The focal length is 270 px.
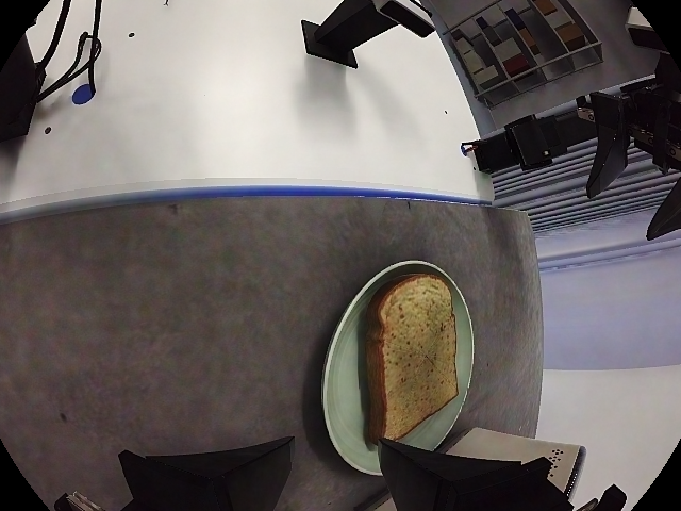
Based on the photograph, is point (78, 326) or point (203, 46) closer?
point (78, 326)

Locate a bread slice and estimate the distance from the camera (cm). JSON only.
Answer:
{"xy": [408, 315], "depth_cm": 20.3}

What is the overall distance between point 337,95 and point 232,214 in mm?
160

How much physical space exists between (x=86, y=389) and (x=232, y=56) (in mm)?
264

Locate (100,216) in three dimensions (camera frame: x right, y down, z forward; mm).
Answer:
(-145, -23, 113)

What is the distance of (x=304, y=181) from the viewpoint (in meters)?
0.20

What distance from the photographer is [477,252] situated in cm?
35.0

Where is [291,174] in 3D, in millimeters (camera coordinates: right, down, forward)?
(-37, -61, 191)

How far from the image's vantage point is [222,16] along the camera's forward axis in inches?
6.33

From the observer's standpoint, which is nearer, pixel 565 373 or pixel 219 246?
pixel 219 246

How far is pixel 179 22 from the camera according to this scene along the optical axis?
0.14 metres

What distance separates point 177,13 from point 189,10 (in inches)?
0.53

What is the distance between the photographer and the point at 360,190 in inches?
9.09

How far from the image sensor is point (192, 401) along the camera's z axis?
0.429 ft

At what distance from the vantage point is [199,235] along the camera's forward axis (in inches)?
5.95

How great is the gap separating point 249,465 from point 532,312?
66.2 cm

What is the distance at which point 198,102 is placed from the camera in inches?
5.96
